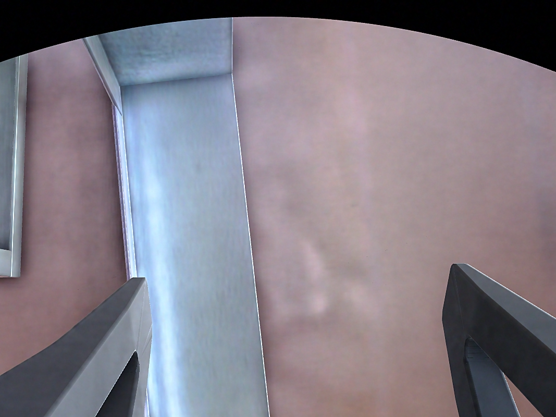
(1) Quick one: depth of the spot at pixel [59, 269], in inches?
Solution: 7.9 inches or so.
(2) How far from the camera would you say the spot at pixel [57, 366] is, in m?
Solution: Estimated at 0.090 meters.
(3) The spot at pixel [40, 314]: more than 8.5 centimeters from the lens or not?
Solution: yes
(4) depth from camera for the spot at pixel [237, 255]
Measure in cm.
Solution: About 20.0 centimeters.
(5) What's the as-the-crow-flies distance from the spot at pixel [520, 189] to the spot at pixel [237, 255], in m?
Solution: My estimate is 0.088 meters.
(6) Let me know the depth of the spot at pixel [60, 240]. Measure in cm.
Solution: Maybe 20.1 centimeters.
